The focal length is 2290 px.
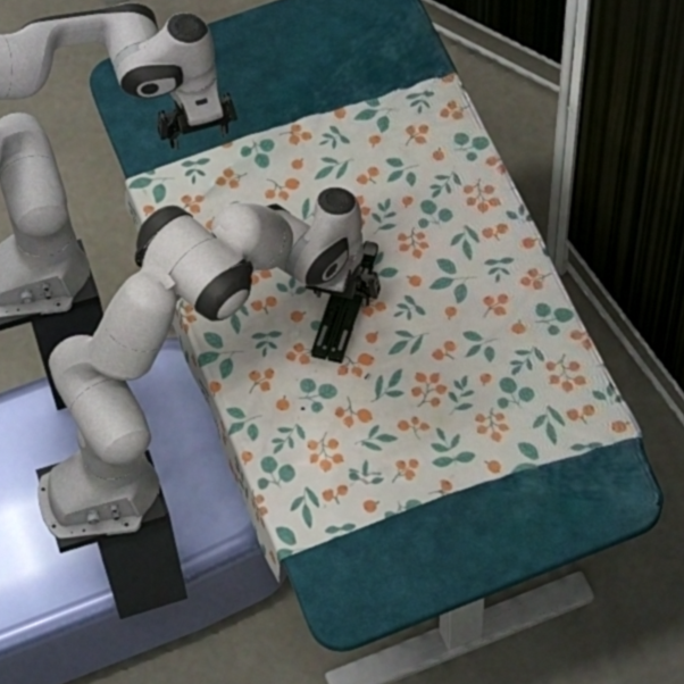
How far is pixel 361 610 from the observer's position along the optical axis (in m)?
4.131

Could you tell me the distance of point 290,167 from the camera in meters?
4.629

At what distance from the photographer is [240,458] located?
4.299 m

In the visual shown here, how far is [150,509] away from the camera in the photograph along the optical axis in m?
4.224

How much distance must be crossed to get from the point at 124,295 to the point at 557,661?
1548 mm

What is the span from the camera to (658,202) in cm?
463.5

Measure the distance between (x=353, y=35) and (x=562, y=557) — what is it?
1.264m

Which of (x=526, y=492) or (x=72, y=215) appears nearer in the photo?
(x=526, y=492)

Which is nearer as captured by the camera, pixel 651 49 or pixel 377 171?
pixel 651 49

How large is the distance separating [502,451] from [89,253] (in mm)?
1497

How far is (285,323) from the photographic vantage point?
444.3cm

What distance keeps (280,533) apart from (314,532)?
0.205ft

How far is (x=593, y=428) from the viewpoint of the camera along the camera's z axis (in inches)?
169.42

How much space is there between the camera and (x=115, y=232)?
5.439 metres

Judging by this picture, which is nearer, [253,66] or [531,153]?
[253,66]

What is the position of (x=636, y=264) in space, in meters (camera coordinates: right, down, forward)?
(0.630, -0.166, 4.896)

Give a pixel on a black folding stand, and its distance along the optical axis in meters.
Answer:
(338,335), 4.410 meters

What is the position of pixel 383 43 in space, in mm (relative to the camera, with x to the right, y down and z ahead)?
(87, -622, 4783)
